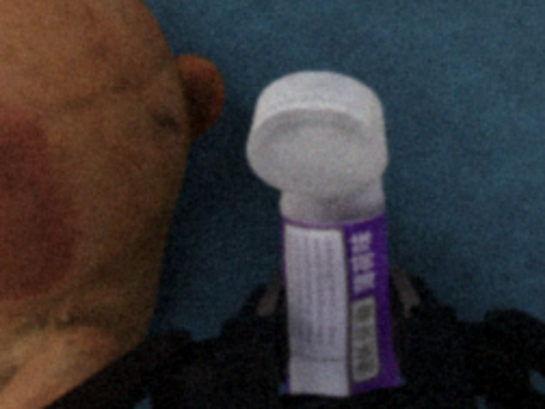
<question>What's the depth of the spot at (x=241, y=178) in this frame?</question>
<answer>Approximately 22.0 cm.</answer>
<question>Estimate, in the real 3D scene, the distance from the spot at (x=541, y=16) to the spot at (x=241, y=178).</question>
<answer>Approximately 16.7 cm.</answer>
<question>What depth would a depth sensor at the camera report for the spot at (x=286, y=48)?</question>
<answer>Approximately 20.6 cm.</answer>
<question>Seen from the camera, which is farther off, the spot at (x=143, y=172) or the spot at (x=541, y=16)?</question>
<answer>The spot at (x=541, y=16).</answer>
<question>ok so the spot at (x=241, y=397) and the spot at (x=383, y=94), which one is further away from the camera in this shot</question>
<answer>The spot at (x=383, y=94).</answer>
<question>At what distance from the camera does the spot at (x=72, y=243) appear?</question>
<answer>Approximately 9.6 cm.</answer>
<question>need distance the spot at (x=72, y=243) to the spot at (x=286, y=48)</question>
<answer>Approximately 14.6 cm.</answer>
